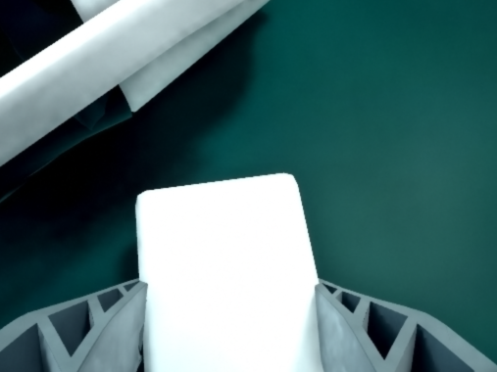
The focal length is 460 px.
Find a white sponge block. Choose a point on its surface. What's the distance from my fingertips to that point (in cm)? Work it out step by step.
Where the fingertips would meet: at (231, 281), depth ≈ 12.0 cm
White sponge block: at (251, 323), depth ≈ 10.3 cm
Ahead = object depth - fingertip depth = 10.3 - 12.0 = -1.7 cm
Right of the fingertips ≈ 0.5 cm
Down from the fingertips ≈ 0.6 cm
Total distance = sqrt(ahead^2 + right^2 + down^2) = sqrt((-1.7)^2 + 0.5^2 + 0.6^2) = 1.9 cm
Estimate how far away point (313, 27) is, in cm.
17.4
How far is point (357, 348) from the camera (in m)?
0.075
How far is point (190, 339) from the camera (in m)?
0.101
